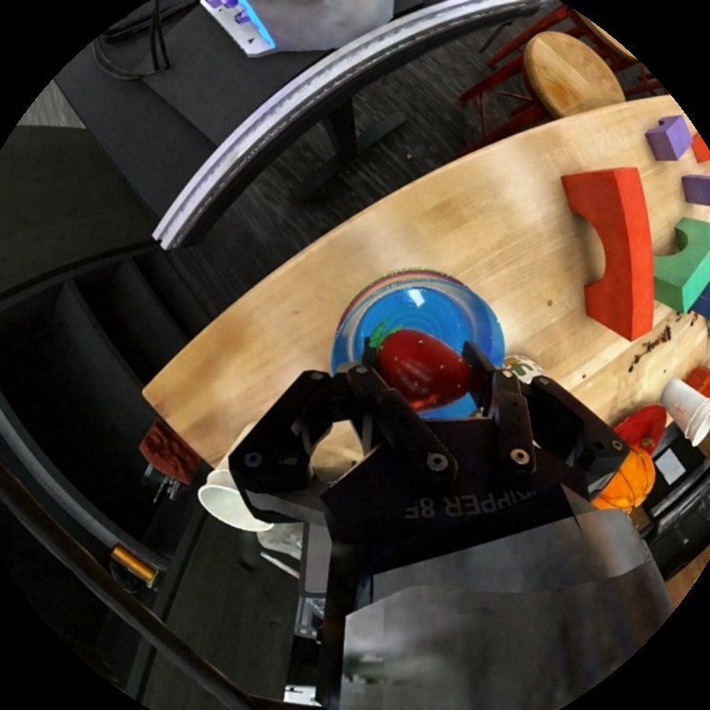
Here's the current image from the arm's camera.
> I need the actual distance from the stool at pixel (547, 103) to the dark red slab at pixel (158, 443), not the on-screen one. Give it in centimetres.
140.6 centimetres
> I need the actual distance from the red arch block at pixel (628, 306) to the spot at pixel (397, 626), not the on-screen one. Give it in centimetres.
27.8 centimetres
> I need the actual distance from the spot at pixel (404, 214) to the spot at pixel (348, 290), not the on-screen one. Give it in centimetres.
8.2 centimetres
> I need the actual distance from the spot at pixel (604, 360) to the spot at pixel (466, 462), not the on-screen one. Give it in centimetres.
33.6 centimetres
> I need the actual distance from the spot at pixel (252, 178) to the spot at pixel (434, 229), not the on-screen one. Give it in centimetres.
20.5 centimetres
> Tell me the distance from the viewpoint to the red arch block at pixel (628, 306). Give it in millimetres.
160 millimetres
